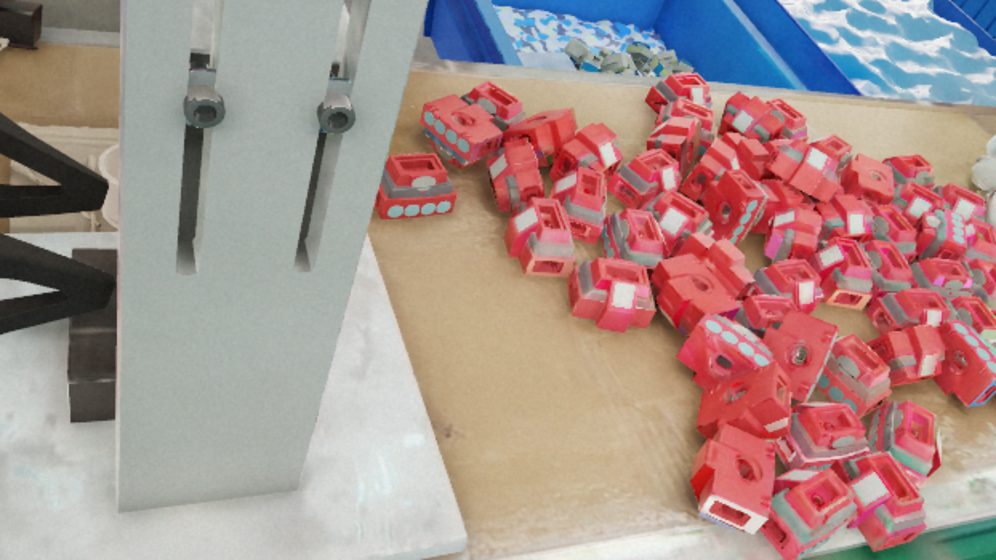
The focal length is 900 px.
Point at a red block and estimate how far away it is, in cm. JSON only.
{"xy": [798, 500], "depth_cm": 44.6}
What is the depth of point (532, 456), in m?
0.45
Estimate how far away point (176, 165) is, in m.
0.24
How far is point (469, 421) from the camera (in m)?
0.46
